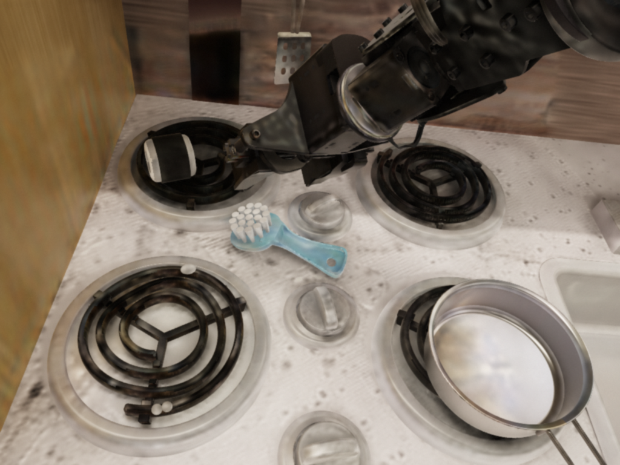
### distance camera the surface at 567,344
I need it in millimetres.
310 mm

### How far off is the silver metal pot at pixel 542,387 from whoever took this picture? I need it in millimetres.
310 mm

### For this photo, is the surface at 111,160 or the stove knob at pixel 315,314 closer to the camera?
the stove knob at pixel 315,314

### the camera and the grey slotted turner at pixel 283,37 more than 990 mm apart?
no

